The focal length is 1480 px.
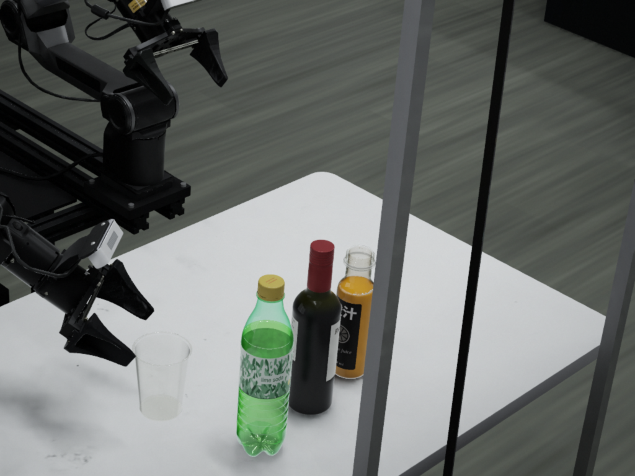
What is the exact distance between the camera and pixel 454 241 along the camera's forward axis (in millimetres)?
2267

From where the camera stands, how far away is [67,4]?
232.9 centimetres

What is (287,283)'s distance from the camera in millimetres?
2130

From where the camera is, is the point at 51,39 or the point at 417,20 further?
the point at 51,39

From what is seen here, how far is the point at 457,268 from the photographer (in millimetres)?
2200

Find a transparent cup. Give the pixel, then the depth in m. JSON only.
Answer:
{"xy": [162, 351], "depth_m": 1.851}

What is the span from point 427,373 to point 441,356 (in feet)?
0.154

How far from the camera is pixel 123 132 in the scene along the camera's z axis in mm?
2181

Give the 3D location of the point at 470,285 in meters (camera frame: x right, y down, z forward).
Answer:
(0.177, 0.055, 1.706)

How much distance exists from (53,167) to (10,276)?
1167 millimetres

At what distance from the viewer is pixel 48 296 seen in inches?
69.30

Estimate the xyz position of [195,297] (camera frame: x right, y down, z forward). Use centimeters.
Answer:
(-17.2, 8.4, 208.1)

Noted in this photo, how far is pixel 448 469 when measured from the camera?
1.848 m

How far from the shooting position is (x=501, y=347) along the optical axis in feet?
6.664

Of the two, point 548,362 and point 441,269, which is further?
point 441,269

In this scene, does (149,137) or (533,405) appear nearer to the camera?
(149,137)

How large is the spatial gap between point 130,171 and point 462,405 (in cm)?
64.9

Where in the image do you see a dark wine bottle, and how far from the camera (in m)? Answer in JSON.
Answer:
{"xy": [319, 356], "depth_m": 1.821}

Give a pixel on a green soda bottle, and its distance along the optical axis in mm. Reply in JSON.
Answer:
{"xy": [269, 391], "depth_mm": 1728}

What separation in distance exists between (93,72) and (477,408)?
2.620ft
